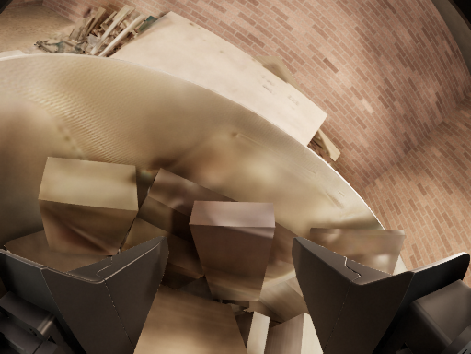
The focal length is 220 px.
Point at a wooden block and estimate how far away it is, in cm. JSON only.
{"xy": [235, 243], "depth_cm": 11.3}
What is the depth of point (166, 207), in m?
0.130
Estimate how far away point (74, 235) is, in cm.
11.9
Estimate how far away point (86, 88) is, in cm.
8.8
